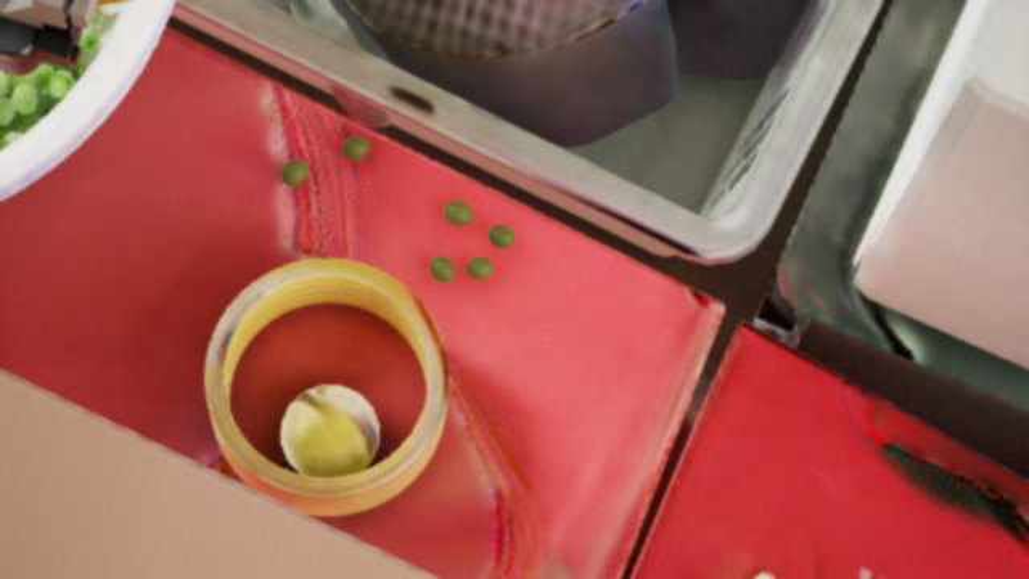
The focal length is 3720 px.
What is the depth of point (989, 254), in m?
1.272
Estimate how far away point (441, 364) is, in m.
1.385
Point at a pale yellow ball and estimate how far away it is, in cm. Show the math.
Location: (325, 428)
Edge pixels: (281, 431), (379, 431)
Apparent size = 379 − 281 = 98 px
Actual size ≈ 3.7 cm
Distance = focal length × actual size / apparent size = 3720 × 3.7 / 98 = 140.4 cm
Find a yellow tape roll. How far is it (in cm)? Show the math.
Location: (394, 476)
Edge pixels: (326, 257), (326, 516)
Apparent size = 516 − 257 = 259 px
Actual size ≈ 9.8 cm
Distance = focal length × actual size / apparent size = 3720 × 9.8 / 259 = 140.8 cm
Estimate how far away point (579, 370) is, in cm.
143.3
